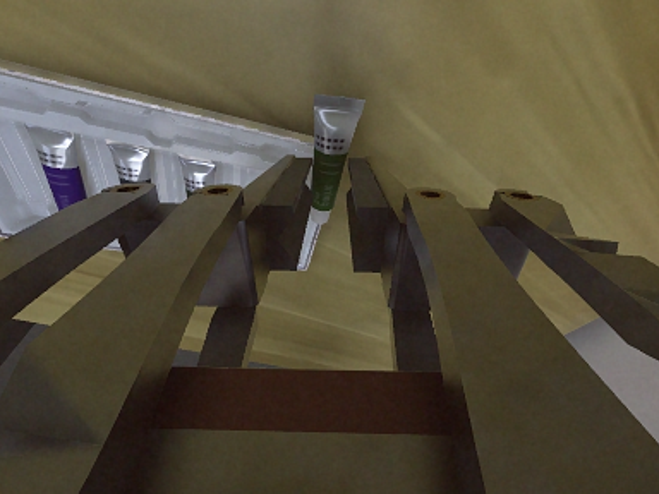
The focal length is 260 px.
Operator: Tell me how far into the scene the spot at (428, 124) sits, measured from the camera.
A) 3.8 inches B) 6.0 inches C) 15.2 inches D) 9.6 inches
Robot: B)
Operator: Report the depth value at the green paint tube @ (328, 148).
A) 4.3 inches B) 18.0 inches C) 8.8 inches D) 37.1 inches
Robot: A)
Operator: Length of the straight line joining the spot at (404, 162) and the green paint tube @ (328, 148)?
A) 1.5 inches B) 3.1 inches
Robot: B)
